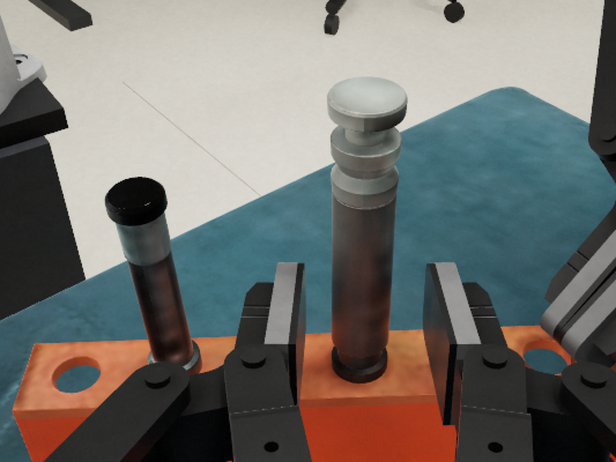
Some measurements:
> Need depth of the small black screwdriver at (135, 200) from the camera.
0.174 metres
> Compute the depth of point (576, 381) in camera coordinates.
0.151 metres
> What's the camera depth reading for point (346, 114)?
0.159 metres
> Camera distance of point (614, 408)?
0.144 metres
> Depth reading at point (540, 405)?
0.152 metres
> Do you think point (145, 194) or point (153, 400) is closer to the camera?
point (153, 400)
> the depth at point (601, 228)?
0.205 metres
